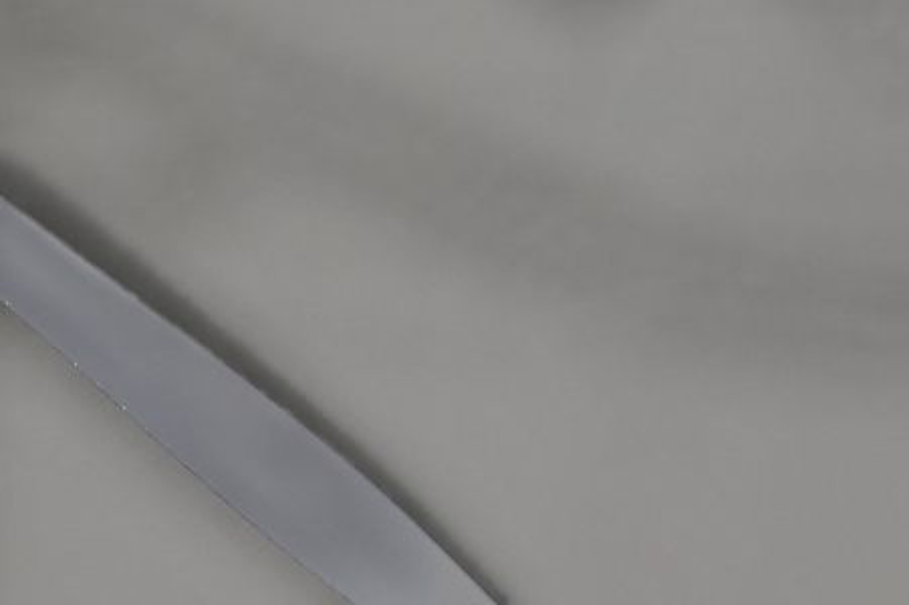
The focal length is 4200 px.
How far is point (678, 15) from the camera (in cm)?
47.6
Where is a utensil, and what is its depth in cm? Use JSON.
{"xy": [186, 408], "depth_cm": 47.3}
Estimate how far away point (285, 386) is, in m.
0.477
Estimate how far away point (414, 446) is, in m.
0.470
